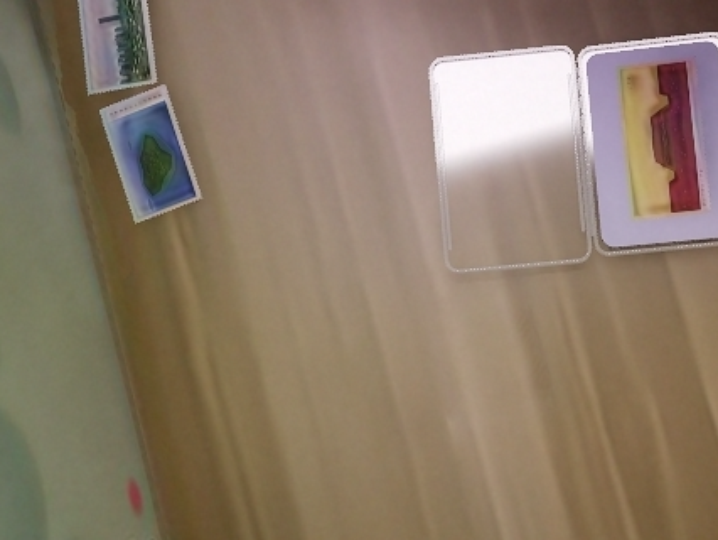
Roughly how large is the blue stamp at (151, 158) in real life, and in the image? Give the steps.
Real size ≈ 5.0 cm
Edges: (132, 98), (168, 210)
Size in the image = √((168 − 132)² + (210 − 98)²) = 118 px
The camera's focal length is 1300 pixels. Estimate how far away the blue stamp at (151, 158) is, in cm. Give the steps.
Distance from the camera = focal length × real size / size in the image = 1300 × 5.0 / 118 = 55.1 cm
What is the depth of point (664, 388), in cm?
49.8
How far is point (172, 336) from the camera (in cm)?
52.9
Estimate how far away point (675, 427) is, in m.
0.497
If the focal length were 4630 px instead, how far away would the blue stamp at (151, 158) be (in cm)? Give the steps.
Distance from the camera = focal length × real size / size in the image = 4630 × 5.0 / 118 = 196.2 cm
